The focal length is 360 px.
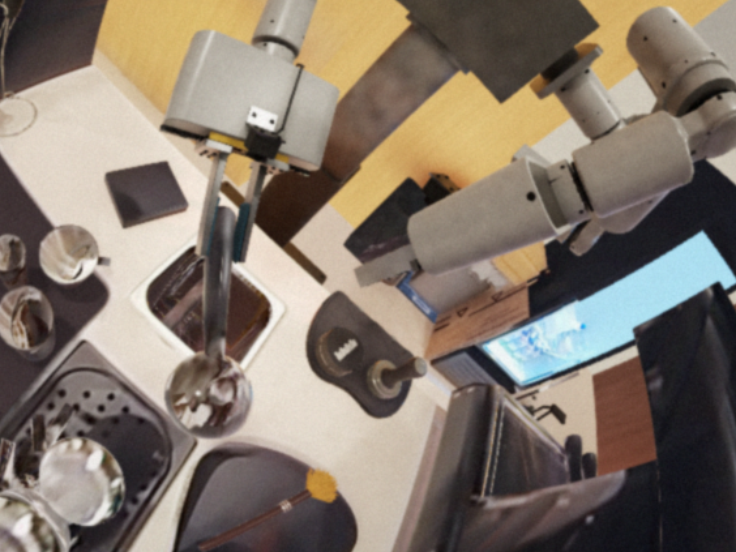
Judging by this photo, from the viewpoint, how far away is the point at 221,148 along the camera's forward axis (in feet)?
0.89

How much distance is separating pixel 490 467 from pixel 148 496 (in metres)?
0.42

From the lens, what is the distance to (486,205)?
18.8cm

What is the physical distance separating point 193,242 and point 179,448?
26.9 cm

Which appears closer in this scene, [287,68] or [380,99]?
[287,68]

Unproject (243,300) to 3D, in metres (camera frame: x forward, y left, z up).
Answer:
(0.515, 0.186, -0.038)

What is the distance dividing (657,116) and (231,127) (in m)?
0.32

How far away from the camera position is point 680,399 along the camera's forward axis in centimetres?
25.0

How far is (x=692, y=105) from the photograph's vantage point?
14.5cm

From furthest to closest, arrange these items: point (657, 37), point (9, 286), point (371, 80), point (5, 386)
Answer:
point (371, 80) → point (9, 286) → point (5, 386) → point (657, 37)

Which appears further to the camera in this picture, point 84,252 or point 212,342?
point 84,252

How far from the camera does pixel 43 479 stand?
16.3 centimetres

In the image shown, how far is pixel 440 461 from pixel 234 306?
391 mm

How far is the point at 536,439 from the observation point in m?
0.54

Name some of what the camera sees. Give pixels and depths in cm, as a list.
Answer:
- portafilter (197, 406): 22.6 cm
- tamper (388, 385): 52.3 cm
- black square scale (133, 208): 38.9 cm
- medium cup (18, 317): 23.6 cm

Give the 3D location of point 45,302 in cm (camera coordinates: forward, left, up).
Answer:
(24.1, 30.4, -2.8)

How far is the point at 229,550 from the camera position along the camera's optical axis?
29.4 cm

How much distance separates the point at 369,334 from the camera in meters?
0.58
